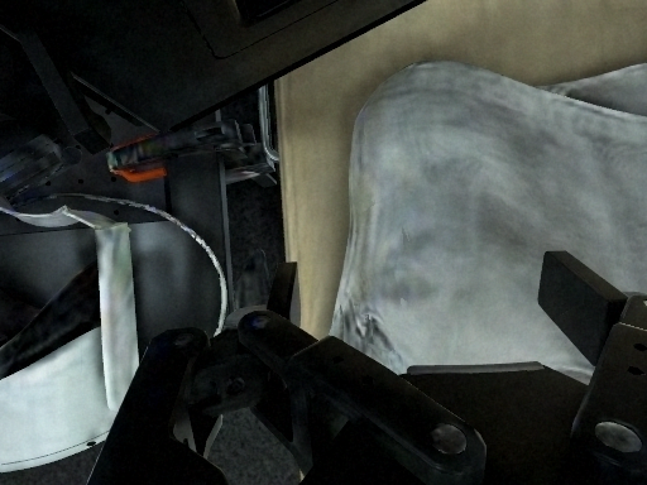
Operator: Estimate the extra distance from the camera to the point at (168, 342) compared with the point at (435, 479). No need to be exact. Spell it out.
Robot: Four centimetres
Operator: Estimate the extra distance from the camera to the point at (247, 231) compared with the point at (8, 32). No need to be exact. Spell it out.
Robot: Ninety-nine centimetres
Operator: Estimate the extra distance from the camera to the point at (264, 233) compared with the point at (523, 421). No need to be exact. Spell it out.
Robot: One hundred one centimetres
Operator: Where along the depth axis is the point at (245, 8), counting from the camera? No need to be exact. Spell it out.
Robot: Fourteen centimetres
